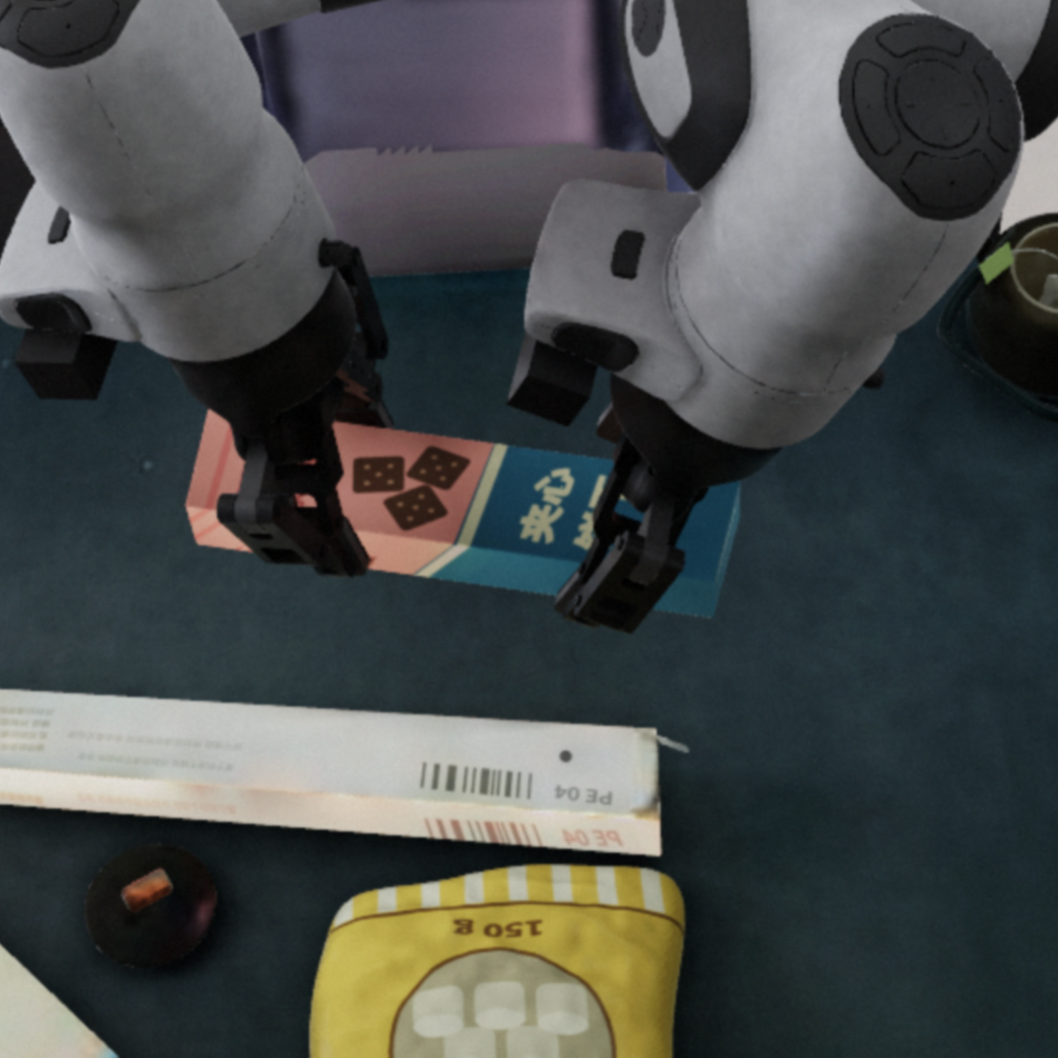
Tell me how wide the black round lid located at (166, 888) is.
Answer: 0.2 ft
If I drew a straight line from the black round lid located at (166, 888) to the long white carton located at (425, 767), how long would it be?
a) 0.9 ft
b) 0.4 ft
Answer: b
